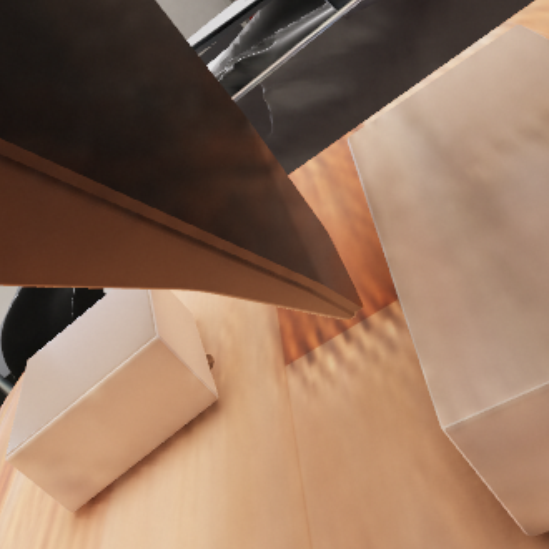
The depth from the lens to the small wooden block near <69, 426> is 3 in.
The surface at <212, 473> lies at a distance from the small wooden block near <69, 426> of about 1 in.
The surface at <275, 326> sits 4 in from the camera.
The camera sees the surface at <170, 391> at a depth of 4 in.
